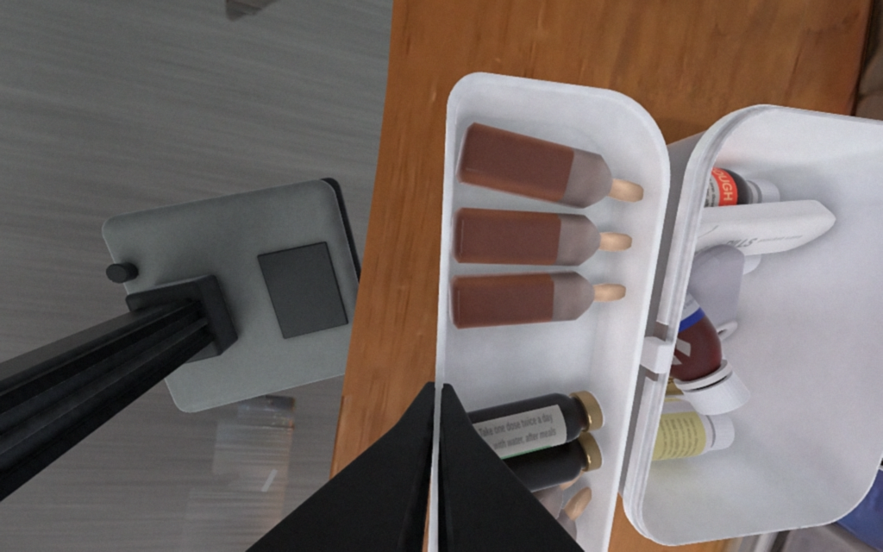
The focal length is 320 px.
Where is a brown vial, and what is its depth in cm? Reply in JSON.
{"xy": [515, 228], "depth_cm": 10.0}
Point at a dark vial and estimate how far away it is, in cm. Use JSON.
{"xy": [521, 420], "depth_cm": 11.3}
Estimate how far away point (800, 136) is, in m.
0.158
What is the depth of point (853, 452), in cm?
19.6
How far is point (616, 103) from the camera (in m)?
0.096
